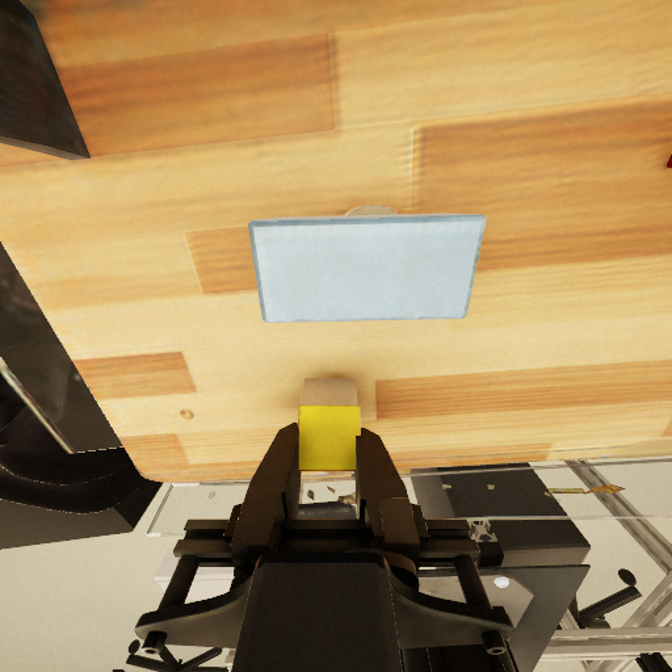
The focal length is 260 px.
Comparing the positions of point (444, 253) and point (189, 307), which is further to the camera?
point (189, 307)

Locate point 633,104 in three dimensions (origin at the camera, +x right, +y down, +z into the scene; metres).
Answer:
(0.114, -0.089, 0.101)

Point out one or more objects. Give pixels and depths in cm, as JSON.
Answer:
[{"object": "yellow roof block", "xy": [318, 425], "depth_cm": 12.3}, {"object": "blue block", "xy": [324, 261], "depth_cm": 7.0}]

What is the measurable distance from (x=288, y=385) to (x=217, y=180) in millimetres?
108

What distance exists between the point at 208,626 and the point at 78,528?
0.388 meters

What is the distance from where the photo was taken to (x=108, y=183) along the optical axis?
0.113 metres

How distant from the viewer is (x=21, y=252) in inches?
4.94

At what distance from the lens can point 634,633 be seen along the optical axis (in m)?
0.311

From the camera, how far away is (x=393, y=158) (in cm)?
10.9

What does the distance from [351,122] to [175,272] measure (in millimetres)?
103

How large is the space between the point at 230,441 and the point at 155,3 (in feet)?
0.671

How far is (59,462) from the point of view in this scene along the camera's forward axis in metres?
0.229

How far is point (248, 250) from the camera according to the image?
125 millimetres

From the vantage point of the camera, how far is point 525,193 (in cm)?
11.4

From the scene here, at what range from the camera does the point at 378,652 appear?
0.147ft

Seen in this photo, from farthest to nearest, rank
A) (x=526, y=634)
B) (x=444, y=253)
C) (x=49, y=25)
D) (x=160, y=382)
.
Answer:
(x=526, y=634) > (x=160, y=382) > (x=49, y=25) > (x=444, y=253)

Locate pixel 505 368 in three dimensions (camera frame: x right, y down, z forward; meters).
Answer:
(0.098, 0.019, 0.152)

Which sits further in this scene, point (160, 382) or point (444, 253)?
point (160, 382)
